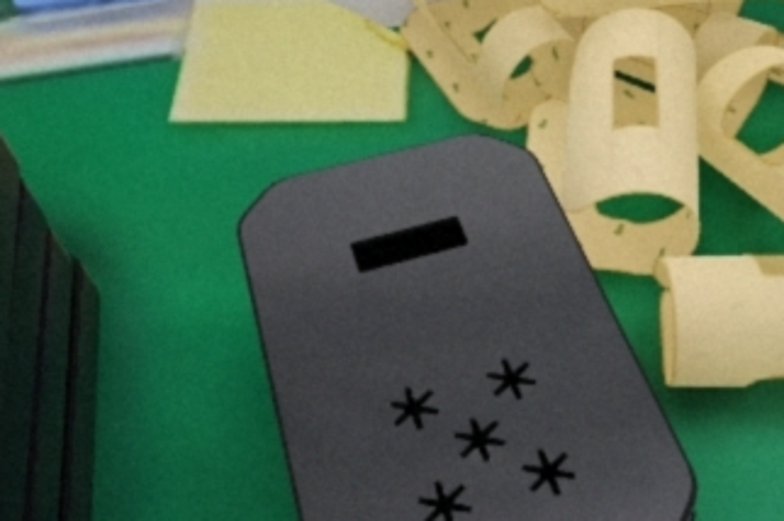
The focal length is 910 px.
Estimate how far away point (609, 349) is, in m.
0.234
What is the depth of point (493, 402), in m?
0.225
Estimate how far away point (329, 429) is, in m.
0.221
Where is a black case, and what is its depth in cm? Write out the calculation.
Pixel: (458, 329)
Edge pixels: (282, 447), (623, 333)
Apparent size = sqrt((623 - 282)**2 + (447 - 333)**2) = 360 px
True size ~ 9.0 cm
Depth = focal length * true size / apparent size = 910 * 9.0 / 360 = 22.8 cm
